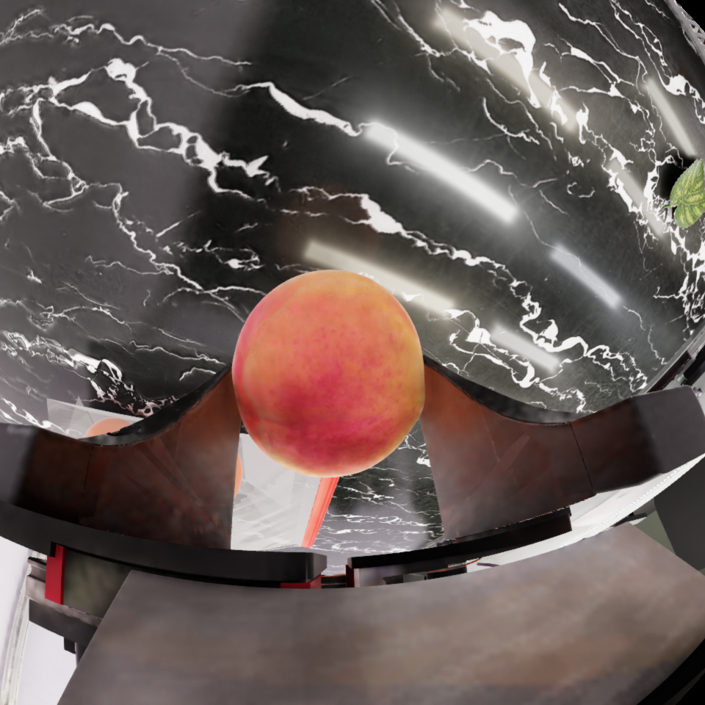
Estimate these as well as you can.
**Question:** Figure out whether the green leaf at pixel (684,214) lies left or right of the hand.
**Answer:** right

**Question:** Given the gripper's current pointing direction, how far ahead of the fingertips is the green leaf at pixel (684,214) in millimeters?
**Answer:** 68 mm

